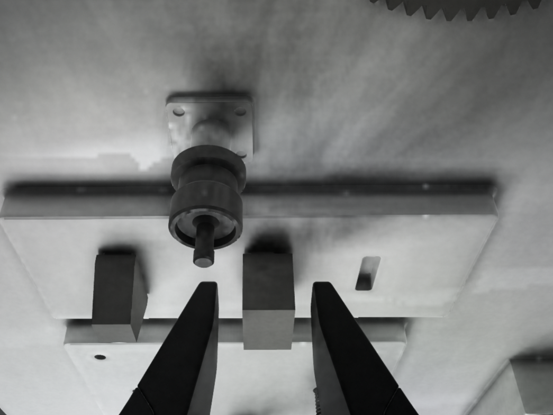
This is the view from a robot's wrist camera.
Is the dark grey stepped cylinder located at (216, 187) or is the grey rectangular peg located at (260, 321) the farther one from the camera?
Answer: Probably the grey rectangular peg.
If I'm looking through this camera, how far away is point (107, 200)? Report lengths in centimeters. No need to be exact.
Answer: It's 14 centimeters away.
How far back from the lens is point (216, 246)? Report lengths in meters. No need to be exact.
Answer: Looks like 0.11 meters.
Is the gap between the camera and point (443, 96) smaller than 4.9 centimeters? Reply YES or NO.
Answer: NO
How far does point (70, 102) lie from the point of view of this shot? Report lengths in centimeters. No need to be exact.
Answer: I'd estimate 12 centimeters.
